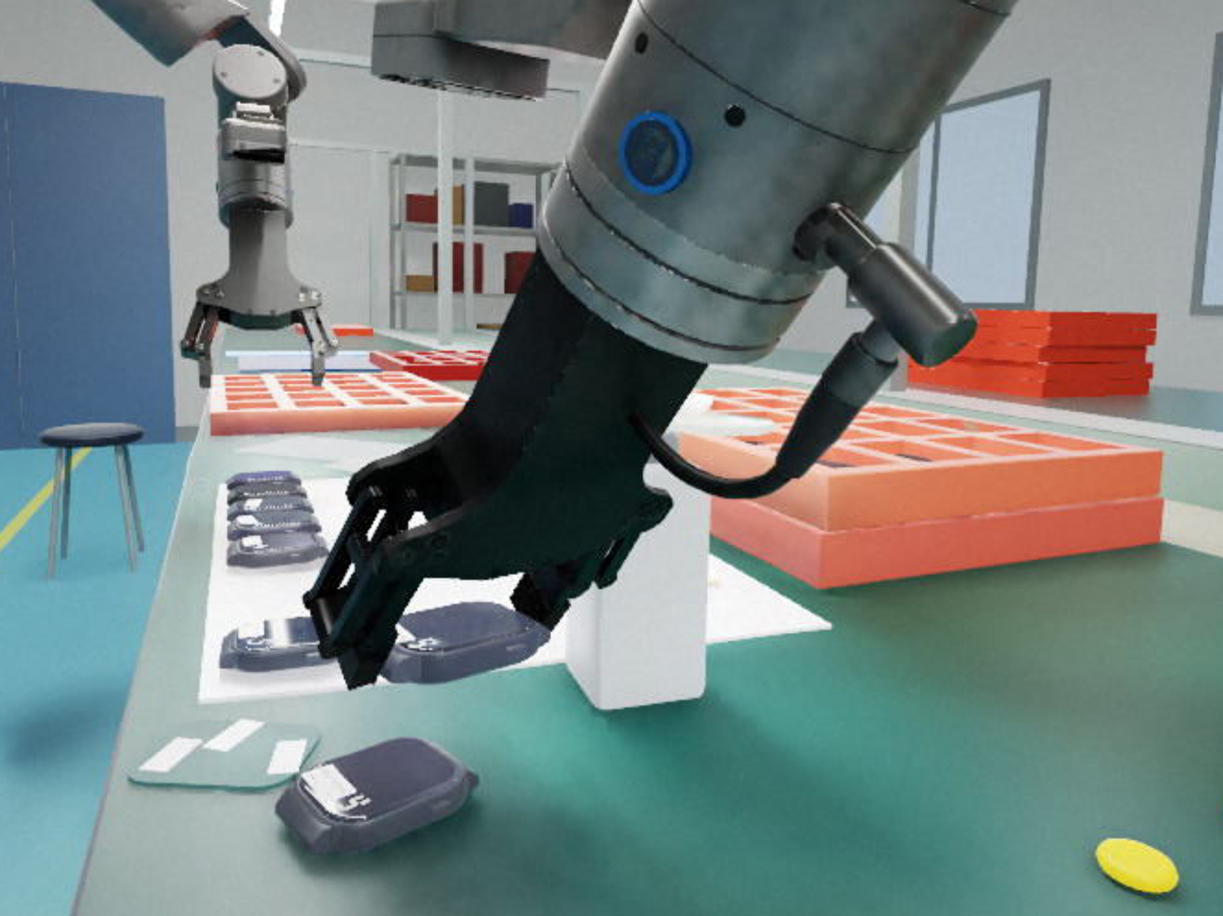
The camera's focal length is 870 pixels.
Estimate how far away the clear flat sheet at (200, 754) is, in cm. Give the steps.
Actual span ≈ 5.7 cm
Opposite edges: (142, 754), (309, 754)
Span in pixels = 309 − 142 = 167 px
Distance from the camera = focal length × actual span / span in pixels = 870 × 5.7 / 167 = 29.7 cm
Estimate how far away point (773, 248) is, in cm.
14.9
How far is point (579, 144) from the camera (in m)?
0.16
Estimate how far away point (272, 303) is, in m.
0.67
